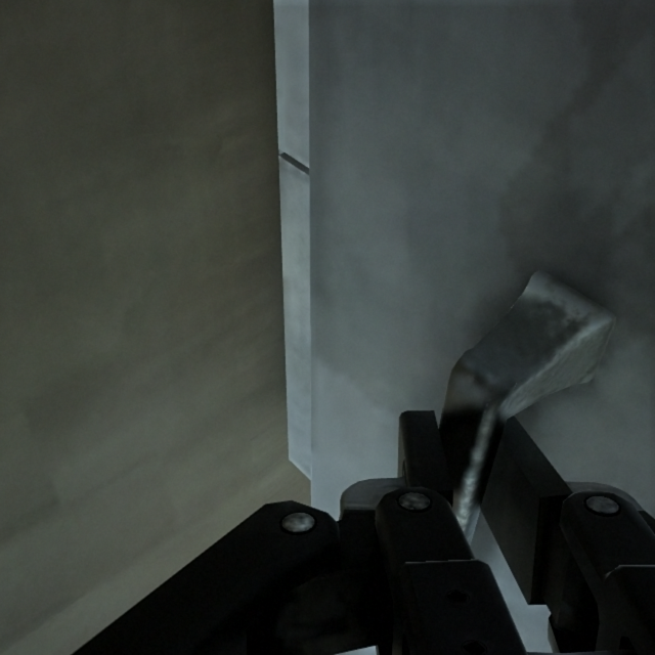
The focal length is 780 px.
1. For my depth test, please say which of point (449,211) and point (179,158) is the farther object.
point (179,158)
2. For my depth test, please say which of point (237,216) and point (347,532) is the farther object.
point (237,216)
3. For my depth test, please say which of point (274,120) and point (2,7) is the farther object.
point (274,120)
4. How far apart are point (449,211) and point (275,289) in real space, point to point, in millimetres? Just the number.
973
5. Not the pixel distance, the real one: how far is point (274,120) from point (179,158), in millimetres? Just the number.
138
6. What is the distance between the camera and point (275,289), in millimetres? Just the number.
1136
7. Measure the straight-line distance from point (237,216) to point (347,532). Give it in millimetres. Just the number.
897
